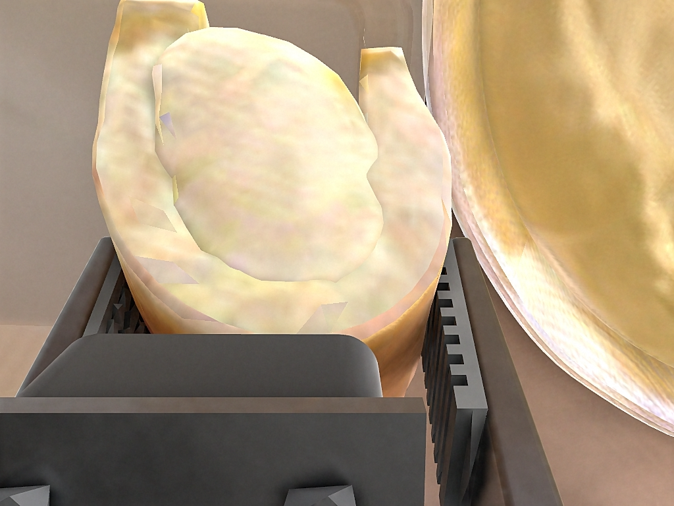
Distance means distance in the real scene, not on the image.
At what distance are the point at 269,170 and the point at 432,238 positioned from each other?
2.6 centimetres

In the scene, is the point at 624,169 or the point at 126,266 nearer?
the point at 126,266

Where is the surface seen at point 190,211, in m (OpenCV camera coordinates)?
(-0.021, -0.006, 0.108)

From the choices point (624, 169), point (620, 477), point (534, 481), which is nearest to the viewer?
point (534, 481)

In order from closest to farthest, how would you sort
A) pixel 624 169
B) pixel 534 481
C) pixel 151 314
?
pixel 534 481
pixel 151 314
pixel 624 169

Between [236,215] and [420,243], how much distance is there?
0.088ft

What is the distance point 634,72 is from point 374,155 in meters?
0.098

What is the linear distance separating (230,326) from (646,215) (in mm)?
134

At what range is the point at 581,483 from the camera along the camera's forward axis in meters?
0.264

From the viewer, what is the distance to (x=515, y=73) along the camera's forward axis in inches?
7.32

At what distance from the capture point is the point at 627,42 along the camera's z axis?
0.179 m

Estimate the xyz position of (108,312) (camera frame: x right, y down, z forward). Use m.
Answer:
(-0.035, 0.009, 0.116)

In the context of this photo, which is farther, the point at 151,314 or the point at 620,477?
the point at 620,477

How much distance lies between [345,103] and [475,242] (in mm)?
85

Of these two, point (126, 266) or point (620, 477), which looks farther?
point (620, 477)

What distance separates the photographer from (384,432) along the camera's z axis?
1.54 inches

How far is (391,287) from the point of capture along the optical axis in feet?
0.349

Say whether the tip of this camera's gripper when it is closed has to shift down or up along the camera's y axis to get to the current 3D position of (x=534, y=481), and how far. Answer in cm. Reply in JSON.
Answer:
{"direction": "down", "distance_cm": 2.0}

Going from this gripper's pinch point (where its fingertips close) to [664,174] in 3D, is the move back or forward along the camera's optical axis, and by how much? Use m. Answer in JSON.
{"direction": "forward", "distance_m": 0.055}

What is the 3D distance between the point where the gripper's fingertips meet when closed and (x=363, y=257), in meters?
0.031

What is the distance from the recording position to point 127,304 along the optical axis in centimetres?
12.6

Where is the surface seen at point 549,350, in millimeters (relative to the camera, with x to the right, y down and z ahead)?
(59, 27, 208)

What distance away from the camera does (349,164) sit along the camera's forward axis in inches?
4.54

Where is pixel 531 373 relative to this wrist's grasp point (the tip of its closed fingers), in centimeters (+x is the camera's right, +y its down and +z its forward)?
(7.2, 3.2, 10.8)

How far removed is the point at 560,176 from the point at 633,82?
28mm

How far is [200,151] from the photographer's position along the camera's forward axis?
0.111m

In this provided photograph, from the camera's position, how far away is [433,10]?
16.9cm
